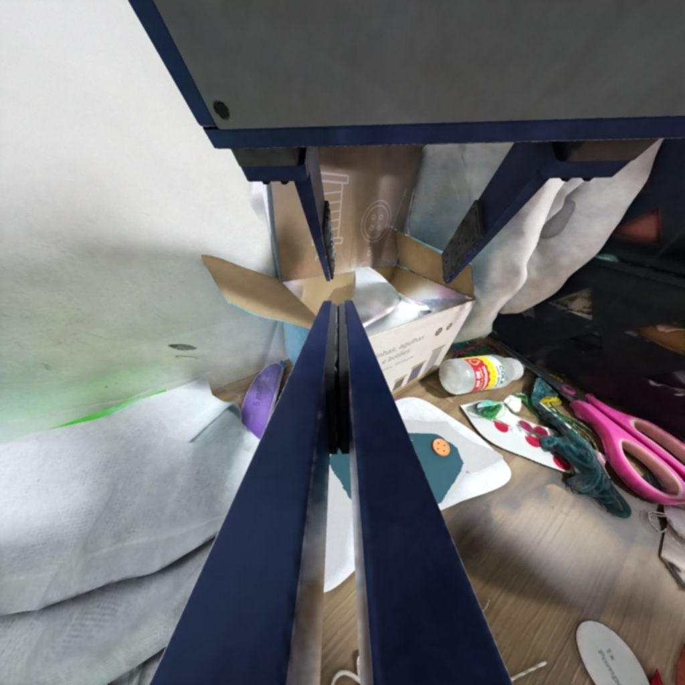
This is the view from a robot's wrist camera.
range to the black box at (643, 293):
17.6 cm
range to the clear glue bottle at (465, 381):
20.6 cm
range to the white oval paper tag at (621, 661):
11.6 cm
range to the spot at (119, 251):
13.9 cm
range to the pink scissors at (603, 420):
19.8 cm
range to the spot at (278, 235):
17.6 cm
